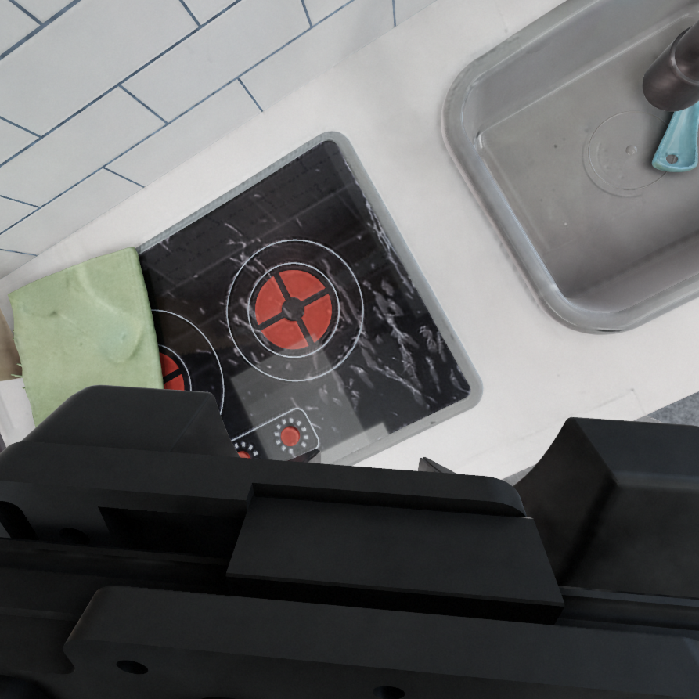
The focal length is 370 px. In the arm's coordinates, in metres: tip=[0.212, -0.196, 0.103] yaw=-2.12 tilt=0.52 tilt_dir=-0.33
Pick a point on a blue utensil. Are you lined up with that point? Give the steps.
Blue utensil: at (674, 138)
Where the gripper would land: (384, 415)
Gap right in the picture: about 0.188 m
Gap up in the picture: about 0.200 m
Picture right, in the arm's axes = (cos(yaw), sin(yaw)) = (cos(-2.12), sin(-2.12)) = (-0.522, -0.853)
Picture up, in the arm's axes = (-sin(yaw), cos(yaw)) = (0.853, -0.522)
Move = gap right * picture right + gap up * picture up = 0.188 * (-0.522, -0.853) + 0.200 * (0.853, -0.522) = (0.072, -0.265) m
New position = tip + move = (0.212, -0.196) + (0.072, -0.265) = (0.284, -0.461) m
Length of the move = sqrt(0.072^2 + (-0.265)^2) = 0.275 m
Lined up (within 0.02 m)? 0.275 >= 0.02, so no
